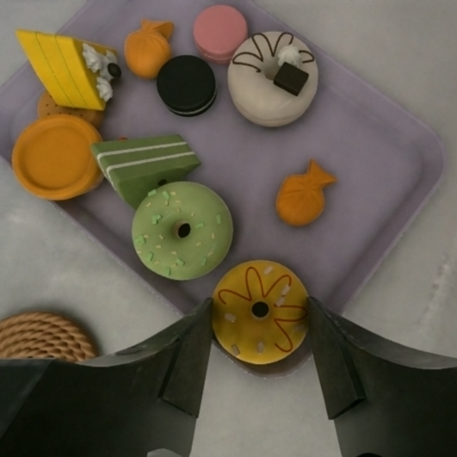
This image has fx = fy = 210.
The small orange pastry located at [294, 203] - right of the hand or not? True or false? True
Need the left-right offset of the orange pastry located at [145, 45] wrt the fingertips. From here, 8.7 centimeters to the left.
Let me know if the orange round disc or the pink macaron is nearer to the fingertips. Looks like the orange round disc.
Along the viewing direction, how far away is the small orange pastry located at [294, 203]? Depth: 14.8 centimeters.
How far must the end effector move forward until its tips are level with the green donut located at [163, 231]? Close to 2.9 centimeters.
What is the lateral distance, with direction, from the gripper tips to the green donut located at [163, 231]? 6.4 centimeters to the left.
What is the forward (approach-axis) distance from the jaw tips to the orange pastry located at [145, 45]? 14.6 centimeters in the pointing direction.
